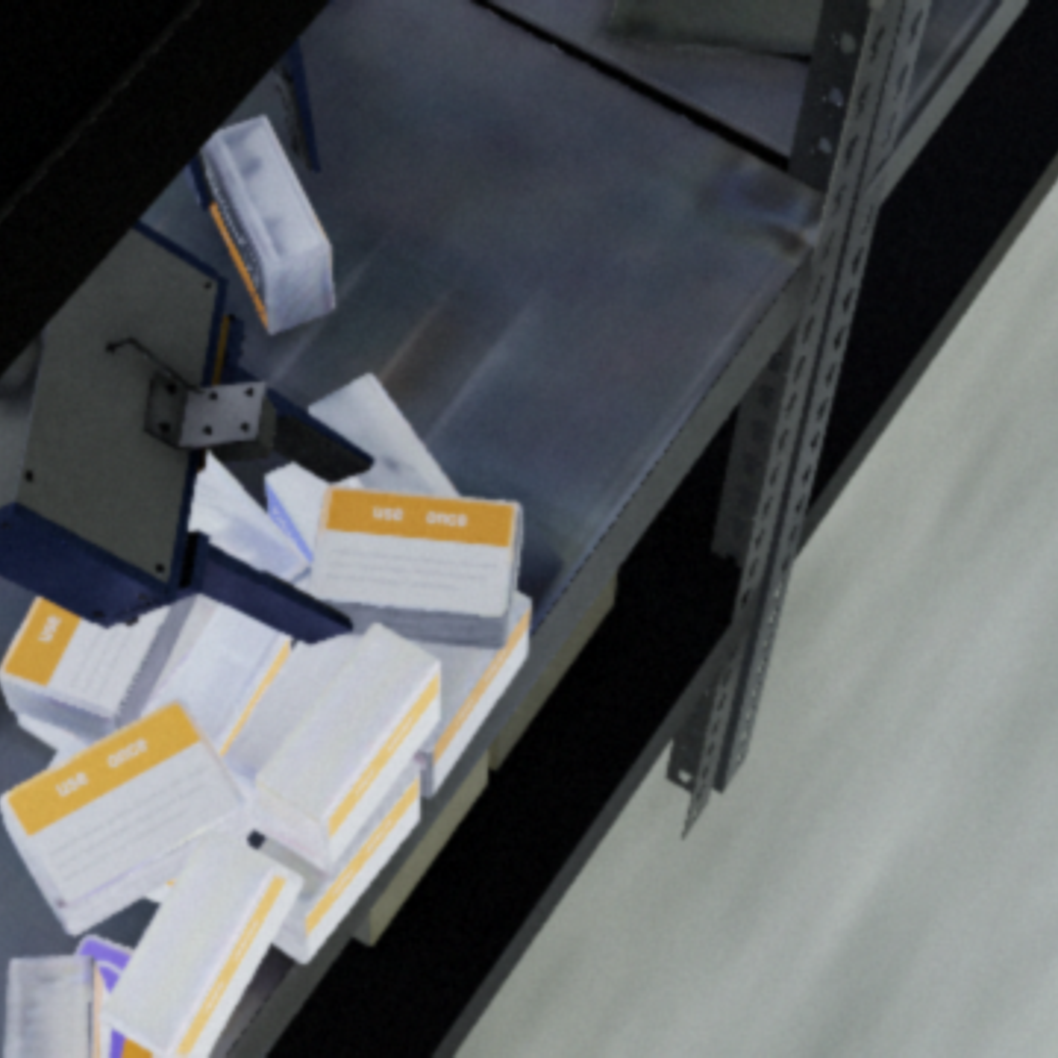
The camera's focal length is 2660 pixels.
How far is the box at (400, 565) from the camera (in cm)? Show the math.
Actual span ≈ 8.8 cm
Edges: (311, 557), (516, 576)
Span in the image = √((516 - 311)² + (576 - 557)²) = 206 px
Distance = focal length × actual span / span in the image = 2660 × 8.8 / 206 = 113.6 cm
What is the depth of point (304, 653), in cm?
115.1
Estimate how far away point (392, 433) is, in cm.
120.5
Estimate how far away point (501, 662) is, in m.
1.169
